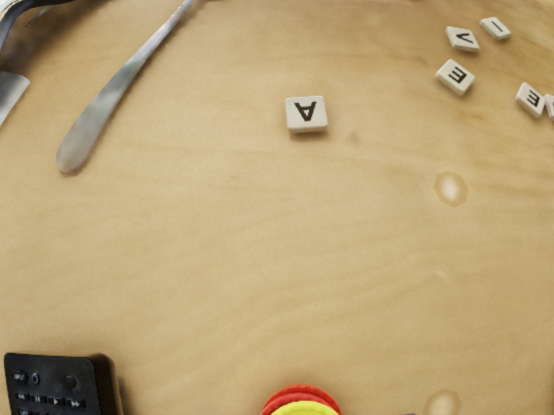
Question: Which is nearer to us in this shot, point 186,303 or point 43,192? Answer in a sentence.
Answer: Point 186,303 is nearer.

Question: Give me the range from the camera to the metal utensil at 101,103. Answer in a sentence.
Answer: The depth is 16.3 centimeters.

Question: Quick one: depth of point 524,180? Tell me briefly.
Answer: 13.8 centimeters from the camera.

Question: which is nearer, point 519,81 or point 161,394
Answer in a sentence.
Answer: Point 161,394 is in front.

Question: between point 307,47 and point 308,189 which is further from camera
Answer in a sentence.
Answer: Point 307,47, it's more distant.

